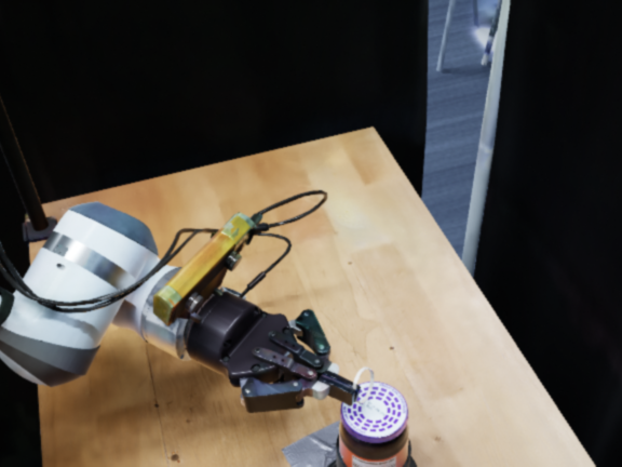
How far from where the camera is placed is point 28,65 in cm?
112.1

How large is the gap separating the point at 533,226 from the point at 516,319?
25.7cm

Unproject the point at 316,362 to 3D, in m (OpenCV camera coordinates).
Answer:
(0.006, 0.125, 0.750)

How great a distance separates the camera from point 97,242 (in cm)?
72.8

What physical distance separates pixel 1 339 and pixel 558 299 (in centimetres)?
104.5

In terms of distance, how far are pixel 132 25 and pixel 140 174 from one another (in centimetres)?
27.4

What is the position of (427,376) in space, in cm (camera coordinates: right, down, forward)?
(14.2, 17.6, 95.9)

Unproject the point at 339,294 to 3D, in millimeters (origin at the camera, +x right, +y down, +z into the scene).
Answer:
(39, 83, 1063)

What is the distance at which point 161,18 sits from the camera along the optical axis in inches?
44.78

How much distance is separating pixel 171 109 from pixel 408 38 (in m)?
0.435

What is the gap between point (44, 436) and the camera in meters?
0.920

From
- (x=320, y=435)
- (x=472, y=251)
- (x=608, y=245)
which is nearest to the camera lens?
(x=320, y=435)

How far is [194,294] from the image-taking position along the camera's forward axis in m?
0.723

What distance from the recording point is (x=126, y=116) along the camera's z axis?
48.34 inches

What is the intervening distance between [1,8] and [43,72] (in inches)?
4.52

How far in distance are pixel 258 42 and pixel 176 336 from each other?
1.987ft

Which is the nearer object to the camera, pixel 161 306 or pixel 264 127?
pixel 161 306

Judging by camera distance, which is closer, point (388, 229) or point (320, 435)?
point (320, 435)

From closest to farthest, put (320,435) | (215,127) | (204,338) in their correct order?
(204,338)
(320,435)
(215,127)

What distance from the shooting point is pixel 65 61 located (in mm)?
1138

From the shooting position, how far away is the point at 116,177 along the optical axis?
130.2 cm

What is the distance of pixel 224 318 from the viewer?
76.2cm

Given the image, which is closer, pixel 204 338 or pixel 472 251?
pixel 204 338
